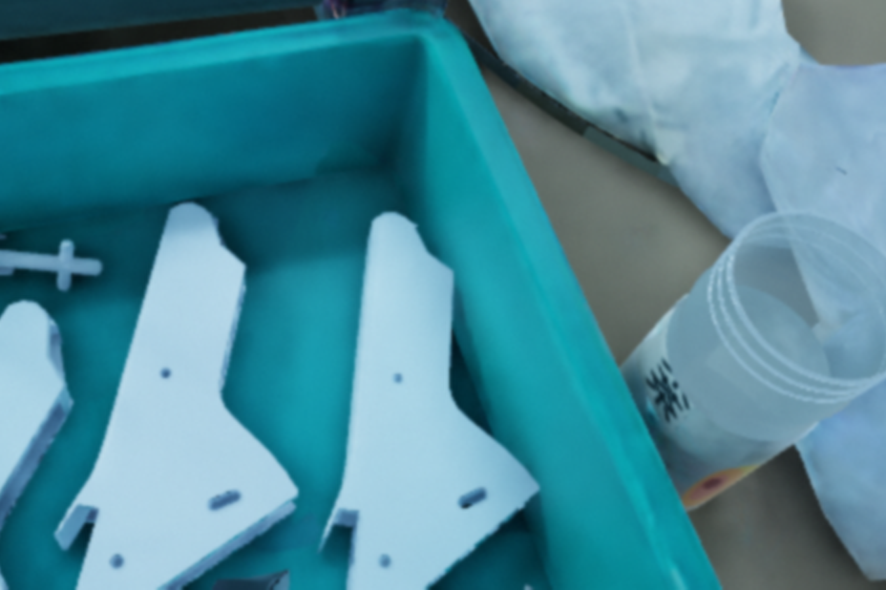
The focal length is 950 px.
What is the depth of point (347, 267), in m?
0.385
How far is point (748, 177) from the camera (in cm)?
40.7
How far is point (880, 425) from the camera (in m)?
0.313
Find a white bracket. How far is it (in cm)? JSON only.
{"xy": [433, 446], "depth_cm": 33.2}
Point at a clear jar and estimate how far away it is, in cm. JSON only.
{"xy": [836, 332], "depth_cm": 29.9}
